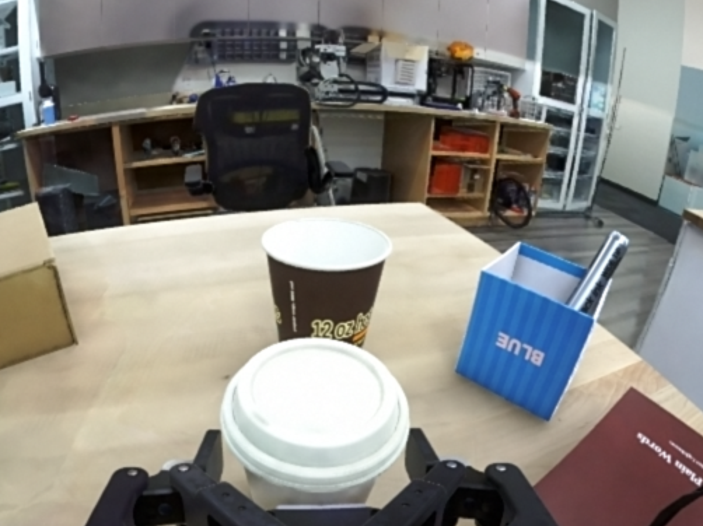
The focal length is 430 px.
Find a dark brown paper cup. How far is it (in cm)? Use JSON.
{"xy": [339, 301], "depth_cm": 26.9}
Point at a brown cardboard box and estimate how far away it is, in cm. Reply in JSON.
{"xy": [18, 309], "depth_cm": 30.8}
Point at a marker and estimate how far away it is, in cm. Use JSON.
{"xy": [593, 284], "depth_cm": 28.0}
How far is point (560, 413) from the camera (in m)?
0.287
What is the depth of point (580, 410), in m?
0.288
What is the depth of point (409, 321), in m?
0.402
